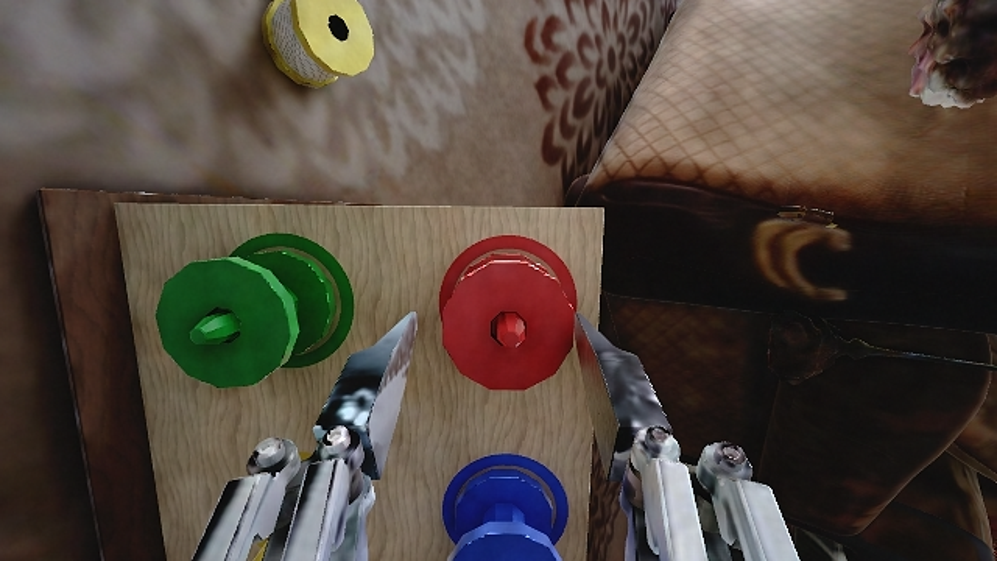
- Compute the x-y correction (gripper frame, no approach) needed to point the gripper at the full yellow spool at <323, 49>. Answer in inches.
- Left 3.7 in, up 3.6 in
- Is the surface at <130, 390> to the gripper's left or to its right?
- Left
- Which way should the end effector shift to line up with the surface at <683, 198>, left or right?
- Right
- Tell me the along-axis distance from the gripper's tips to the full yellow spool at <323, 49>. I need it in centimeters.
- ~11.7 cm
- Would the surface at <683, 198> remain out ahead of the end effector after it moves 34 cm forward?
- No
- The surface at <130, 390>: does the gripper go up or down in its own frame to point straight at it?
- Down
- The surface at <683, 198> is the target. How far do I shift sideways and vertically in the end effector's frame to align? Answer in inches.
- Right 7.6 in, down 1.4 in
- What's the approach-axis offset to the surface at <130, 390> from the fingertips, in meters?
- ~0.005 m
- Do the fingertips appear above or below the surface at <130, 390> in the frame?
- Above
